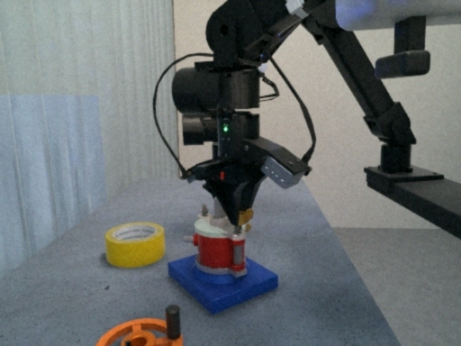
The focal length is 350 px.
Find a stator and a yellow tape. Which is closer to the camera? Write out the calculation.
Stator: at (213, 258), depth ≈ 52.2 cm
Yellow tape: at (134, 237), depth ≈ 70.3 cm
Depths: 52.2 < 70.3
Answer: stator
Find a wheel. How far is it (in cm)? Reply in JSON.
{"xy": [145, 323], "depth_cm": 42.7}
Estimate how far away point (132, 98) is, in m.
1.304
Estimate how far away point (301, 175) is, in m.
0.443
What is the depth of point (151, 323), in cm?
42.7
